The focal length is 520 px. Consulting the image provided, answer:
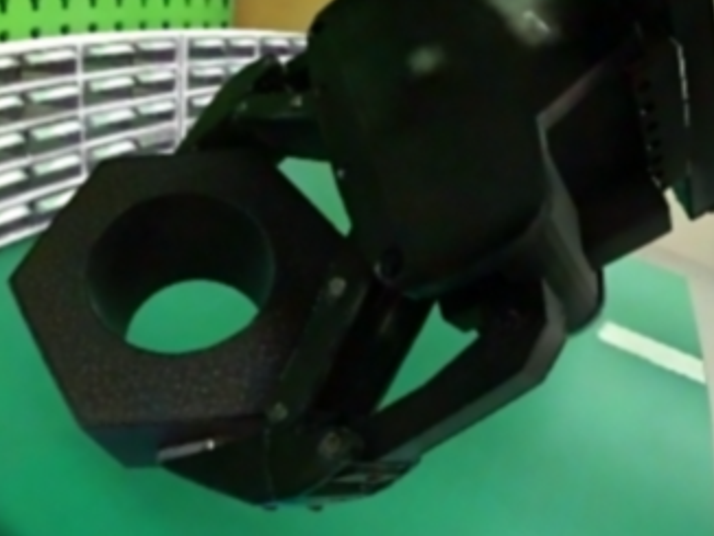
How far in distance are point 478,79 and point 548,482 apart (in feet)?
1.035

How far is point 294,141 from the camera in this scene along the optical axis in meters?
0.150

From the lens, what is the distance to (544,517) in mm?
293

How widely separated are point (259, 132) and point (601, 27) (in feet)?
0.350

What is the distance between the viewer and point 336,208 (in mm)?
719

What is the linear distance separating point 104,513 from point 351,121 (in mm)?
259

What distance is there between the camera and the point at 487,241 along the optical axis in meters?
0.073

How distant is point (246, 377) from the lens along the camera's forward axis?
0.117 metres

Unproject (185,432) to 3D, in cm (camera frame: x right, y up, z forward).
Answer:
(-4.0, -3.9, 11.5)

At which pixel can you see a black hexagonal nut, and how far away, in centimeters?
(68,298), 11.9 centimeters

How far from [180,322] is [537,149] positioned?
39.8 cm

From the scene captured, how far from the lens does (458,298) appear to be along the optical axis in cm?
11.0

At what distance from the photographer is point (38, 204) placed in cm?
50.6

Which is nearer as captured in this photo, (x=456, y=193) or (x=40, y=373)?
(x=456, y=193)

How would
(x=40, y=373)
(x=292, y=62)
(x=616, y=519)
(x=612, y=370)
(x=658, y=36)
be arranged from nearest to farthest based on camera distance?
(x=658, y=36)
(x=292, y=62)
(x=616, y=519)
(x=40, y=373)
(x=612, y=370)

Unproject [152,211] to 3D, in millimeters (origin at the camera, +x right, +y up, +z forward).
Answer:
(-60, 17, 145)

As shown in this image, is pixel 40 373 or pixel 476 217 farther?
pixel 40 373

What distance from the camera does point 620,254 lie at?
0.102 metres
